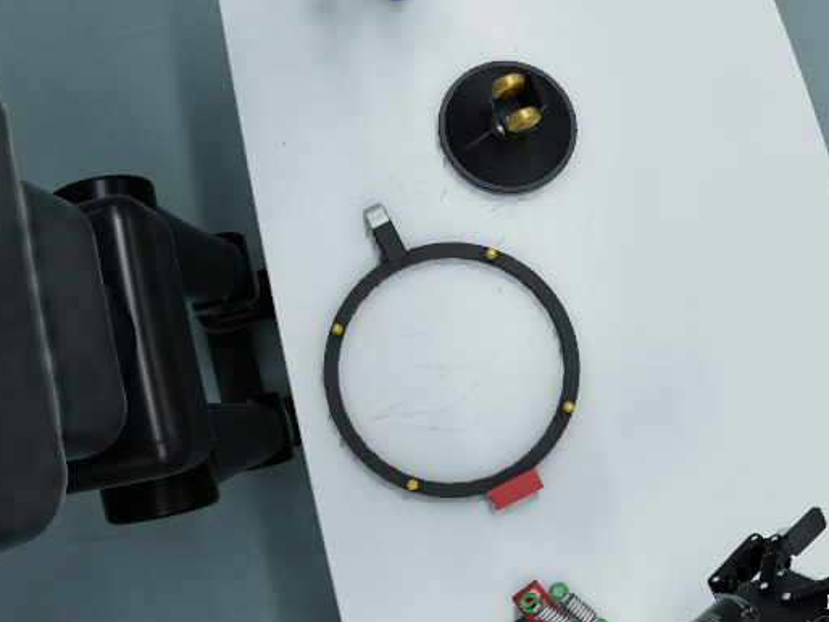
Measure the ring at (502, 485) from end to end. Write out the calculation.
Physical size ≈ 22.8 cm
Edge pixels: (330, 329), (577, 398)
Size in pixels = √((577 − 330)² + (398 − 329)²) = 256 px
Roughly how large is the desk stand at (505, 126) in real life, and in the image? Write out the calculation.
Physical size ≈ 13.1 cm
Edge pixels: (444, 96), (569, 159)
Size in pixels = √((569 − 444)² + (159 − 96)²) = 140 px
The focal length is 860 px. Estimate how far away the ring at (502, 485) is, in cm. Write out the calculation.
Distance from the camera = focal length × physical size / size in pixels = 860 × 22.8 / 256 = 76.6 cm
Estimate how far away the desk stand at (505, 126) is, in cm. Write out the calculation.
Distance from the camera = focal length × physical size / size in pixels = 860 × 13.1 / 140 = 80.5 cm
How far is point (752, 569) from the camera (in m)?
0.584
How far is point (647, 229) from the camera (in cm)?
78.1
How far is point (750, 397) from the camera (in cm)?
74.4
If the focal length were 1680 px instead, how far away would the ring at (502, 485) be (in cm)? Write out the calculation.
Distance from the camera = focal length × physical size / size in pixels = 1680 × 22.8 / 256 = 149.6 cm
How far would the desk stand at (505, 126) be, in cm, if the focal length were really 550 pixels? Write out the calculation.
Distance from the camera = focal length × physical size / size in pixels = 550 × 13.1 / 140 = 51.5 cm
